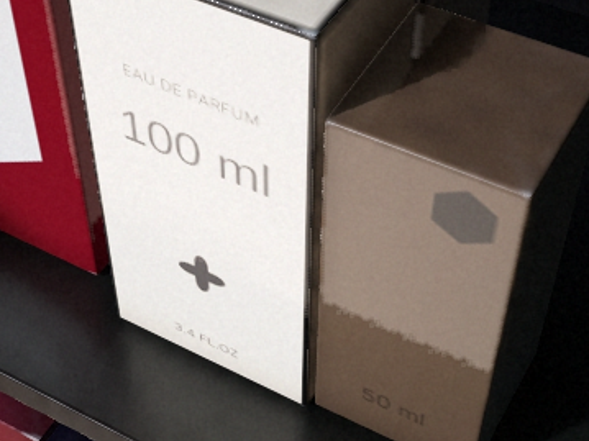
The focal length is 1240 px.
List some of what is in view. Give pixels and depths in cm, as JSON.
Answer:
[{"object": "brown box", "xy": [460, 240], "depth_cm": 28.5}]

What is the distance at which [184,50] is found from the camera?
0.285 m

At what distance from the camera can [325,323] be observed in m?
0.334

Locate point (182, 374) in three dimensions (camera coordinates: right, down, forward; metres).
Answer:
(-0.034, 0.047, 0.373)

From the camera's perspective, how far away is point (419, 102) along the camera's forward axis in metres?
0.285

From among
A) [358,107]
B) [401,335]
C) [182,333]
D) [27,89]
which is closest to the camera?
[358,107]

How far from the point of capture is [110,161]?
0.330 meters

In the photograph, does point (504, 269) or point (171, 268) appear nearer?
point (504, 269)

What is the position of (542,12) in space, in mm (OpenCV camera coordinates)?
(97, -82, 491)

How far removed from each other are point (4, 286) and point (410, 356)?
14.4 cm

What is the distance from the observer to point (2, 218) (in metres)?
0.404

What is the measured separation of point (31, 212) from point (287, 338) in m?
0.101

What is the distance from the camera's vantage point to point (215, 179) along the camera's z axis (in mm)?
312

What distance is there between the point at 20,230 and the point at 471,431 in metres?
0.163

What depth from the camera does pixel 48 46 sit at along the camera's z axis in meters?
0.328

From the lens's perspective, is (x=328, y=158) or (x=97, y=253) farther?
(x=97, y=253)

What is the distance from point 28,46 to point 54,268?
0.093 meters

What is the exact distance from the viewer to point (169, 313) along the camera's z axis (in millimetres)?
368
